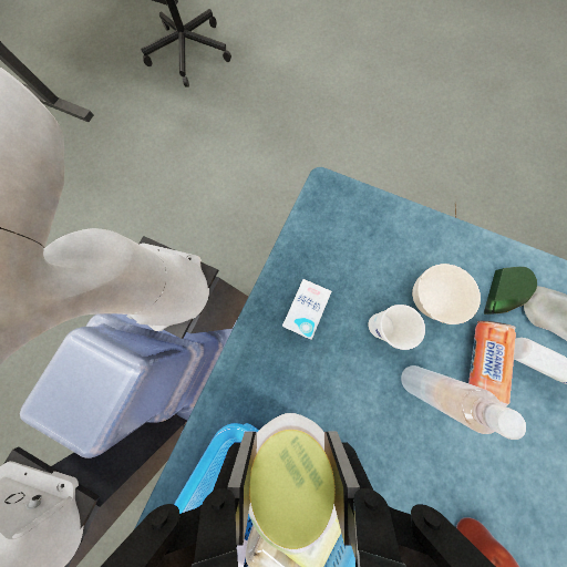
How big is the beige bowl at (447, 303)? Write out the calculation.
Physical size ≈ 12.4 cm
Opposite edges: (418, 279), (477, 308)
Apparent size = sqrt((477 - 418)^2 + (308 - 279)^2) = 66 px
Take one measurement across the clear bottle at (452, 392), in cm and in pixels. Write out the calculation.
Physical size ≈ 5.7 cm
Opposite edges: (443, 412), (459, 380)
Apparent size = sqrt((459 - 443)^2 + (412 - 380)^2) = 36 px
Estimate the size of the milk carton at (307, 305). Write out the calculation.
Physical size ≈ 10.7 cm
Opposite edges: (296, 332), (317, 284)
Apparent size = sqrt((317 - 296)^2 + (332 - 284)^2) = 52 px
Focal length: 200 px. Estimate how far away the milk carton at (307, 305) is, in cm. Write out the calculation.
Depth = focal length * physical size / apparent size = 200 * 10.7 / 52 = 41.2 cm
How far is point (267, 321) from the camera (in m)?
0.452
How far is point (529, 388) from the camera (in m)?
0.417
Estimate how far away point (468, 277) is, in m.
0.406
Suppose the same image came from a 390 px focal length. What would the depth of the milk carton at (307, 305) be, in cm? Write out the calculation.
Depth = focal length * physical size / apparent size = 390 * 10.7 / 52 = 80.2 cm
